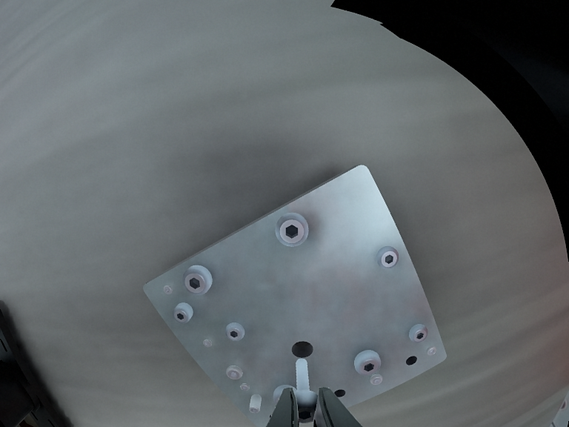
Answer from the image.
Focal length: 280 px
measured distance point (129, 330) to point (160, 310) (cm) ... 7.9
depth of the silver metal hardware located at (341, 293) (cm) ... 11.3
range to point (253, 290) (cm) ... 11.5
range to point (87, 350) (cm) ... 17.4
the silver metal hardware located at (341, 293) ↔ point (301, 374) distance (cm) ... 3.8
nearer of point (129, 330) and point (301, 374) ... point (301, 374)
point (87, 350) ↔ point (136, 180) distance (cm) ... 15.7
